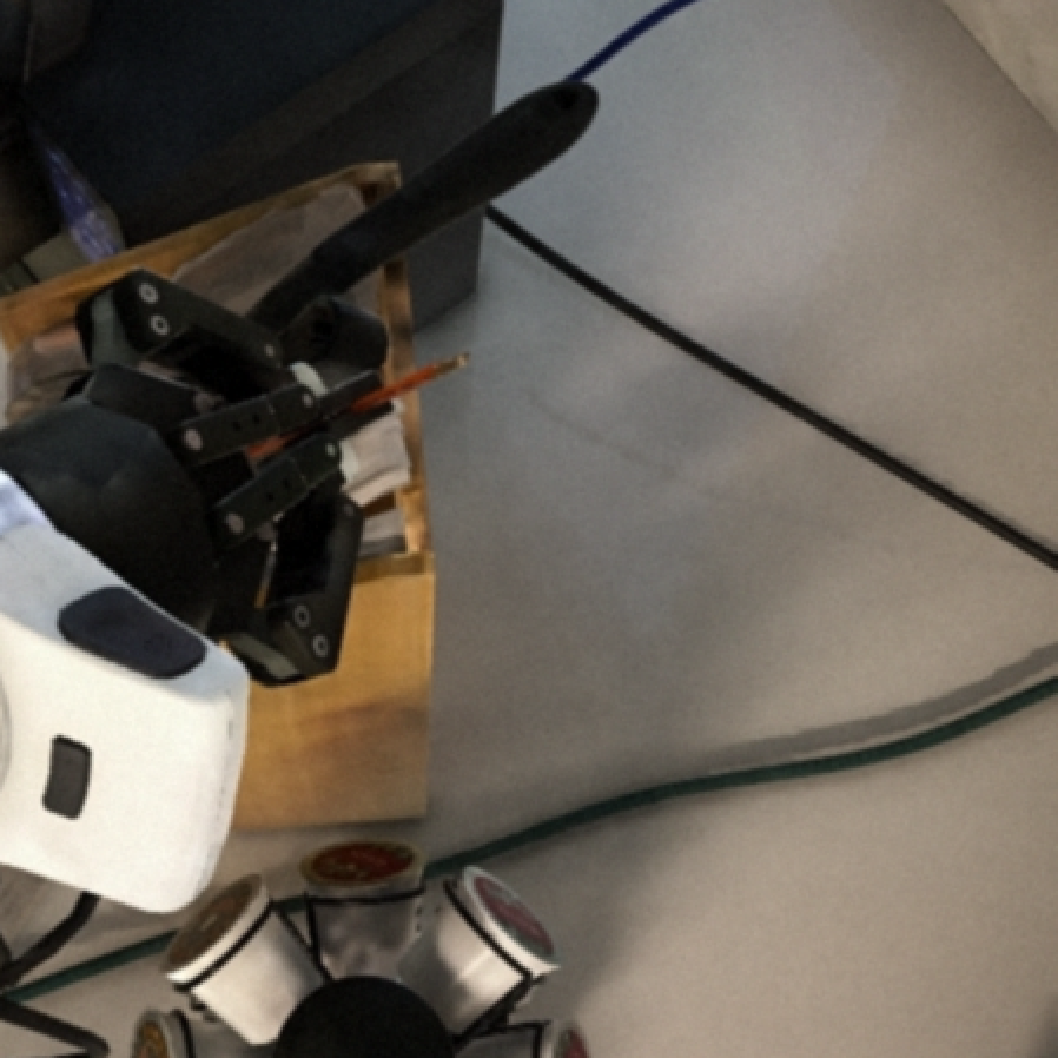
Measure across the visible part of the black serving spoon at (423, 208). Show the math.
True span ≈ 2.2 cm
Edges: (405, 181), (438, 230)
Span in the image = √((438 - 405)² + (230 - 181)²) = 59 px
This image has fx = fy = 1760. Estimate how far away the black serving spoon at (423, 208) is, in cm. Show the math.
Depth = focal length × true span / span in the image = 1760 × 2.2 / 59 = 65.6 cm
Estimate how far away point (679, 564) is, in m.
1.03
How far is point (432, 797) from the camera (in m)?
0.99
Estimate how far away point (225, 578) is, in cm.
48.6
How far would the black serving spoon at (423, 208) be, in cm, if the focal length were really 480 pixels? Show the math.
Depth = focal length × true span / span in the image = 480 × 2.2 / 59 = 17.9 cm
